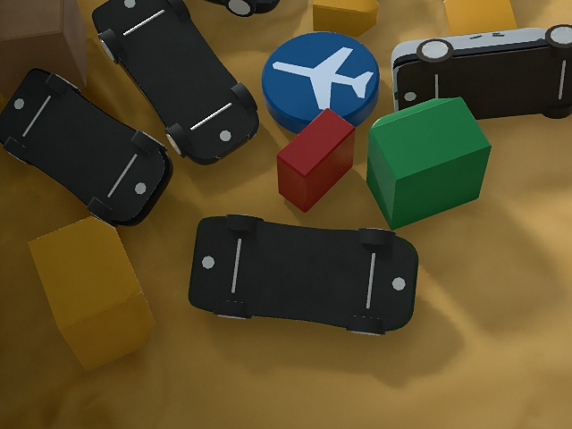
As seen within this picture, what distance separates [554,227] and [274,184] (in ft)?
0.294

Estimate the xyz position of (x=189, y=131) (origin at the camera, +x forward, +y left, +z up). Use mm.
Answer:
(301, 31, 27)

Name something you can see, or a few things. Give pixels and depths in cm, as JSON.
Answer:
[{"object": "yellow toy brick", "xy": [94, 281], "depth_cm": 25.2}, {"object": "black toy car", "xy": [205, 95], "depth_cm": 30.4}, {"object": "blue round disc", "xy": [333, 70], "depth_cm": 31.0}, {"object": "overturned toy car", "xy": [255, 252], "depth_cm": 26.9}, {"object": "green toy brick", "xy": [436, 171], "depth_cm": 26.6}, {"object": "small red block", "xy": [302, 167], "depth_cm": 27.4}]

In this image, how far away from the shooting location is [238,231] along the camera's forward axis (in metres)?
0.271

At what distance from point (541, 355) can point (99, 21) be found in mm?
176

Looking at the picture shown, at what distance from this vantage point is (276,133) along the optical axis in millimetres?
311

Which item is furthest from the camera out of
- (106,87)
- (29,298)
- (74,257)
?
(106,87)

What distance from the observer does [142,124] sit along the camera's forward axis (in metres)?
0.318

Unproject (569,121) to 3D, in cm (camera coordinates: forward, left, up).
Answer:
(30.4, -9.4, 3.1)

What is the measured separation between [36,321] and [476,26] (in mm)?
173

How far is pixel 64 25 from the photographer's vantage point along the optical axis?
30.3 cm

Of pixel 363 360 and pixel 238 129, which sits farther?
pixel 238 129

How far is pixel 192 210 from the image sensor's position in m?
0.298

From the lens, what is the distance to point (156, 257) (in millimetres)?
290

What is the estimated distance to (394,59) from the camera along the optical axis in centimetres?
28.9

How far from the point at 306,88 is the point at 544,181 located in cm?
8.3

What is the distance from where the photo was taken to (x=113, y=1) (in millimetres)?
307
